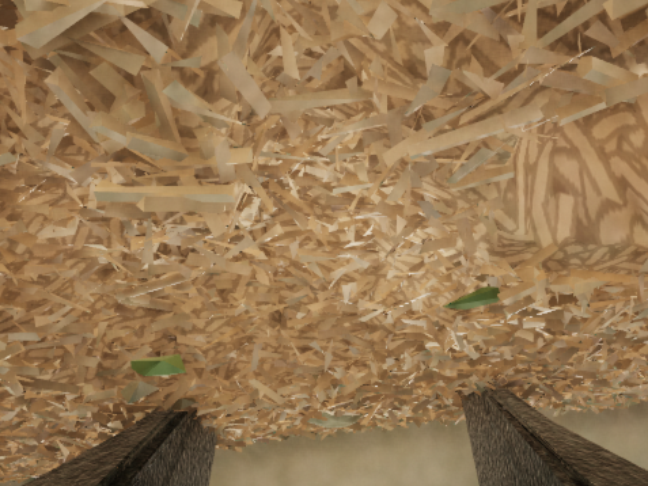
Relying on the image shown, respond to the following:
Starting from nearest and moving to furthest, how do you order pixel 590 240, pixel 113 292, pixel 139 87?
pixel 139 87
pixel 590 240
pixel 113 292

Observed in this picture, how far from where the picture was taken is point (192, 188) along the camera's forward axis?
0.053 metres

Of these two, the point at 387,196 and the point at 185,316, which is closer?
the point at 387,196

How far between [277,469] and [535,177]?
0.151 m

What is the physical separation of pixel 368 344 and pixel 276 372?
21mm

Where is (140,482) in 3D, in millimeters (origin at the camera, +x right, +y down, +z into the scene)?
(-30, 39, 92)

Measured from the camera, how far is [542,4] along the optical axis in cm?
4.7

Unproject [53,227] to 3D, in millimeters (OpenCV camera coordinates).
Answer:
(-37, -2, 78)

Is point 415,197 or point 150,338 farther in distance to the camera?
point 150,338

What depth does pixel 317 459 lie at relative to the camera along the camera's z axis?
0.628 ft

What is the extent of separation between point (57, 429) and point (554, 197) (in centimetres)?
10.5

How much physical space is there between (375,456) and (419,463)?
15 millimetres

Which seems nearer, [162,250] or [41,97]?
[41,97]

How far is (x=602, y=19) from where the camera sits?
0.050 meters

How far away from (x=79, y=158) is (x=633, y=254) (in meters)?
0.076

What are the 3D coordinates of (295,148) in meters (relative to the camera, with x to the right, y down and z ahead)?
(-0.004, -0.012, 0.072)

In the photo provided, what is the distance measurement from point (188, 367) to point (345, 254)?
0.041m

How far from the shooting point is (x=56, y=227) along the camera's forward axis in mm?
80

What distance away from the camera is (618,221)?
0.074 metres

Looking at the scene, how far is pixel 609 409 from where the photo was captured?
0.188 meters

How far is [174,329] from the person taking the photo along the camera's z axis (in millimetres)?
107

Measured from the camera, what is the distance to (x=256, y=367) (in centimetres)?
11.2

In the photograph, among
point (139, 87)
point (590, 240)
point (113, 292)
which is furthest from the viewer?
point (113, 292)
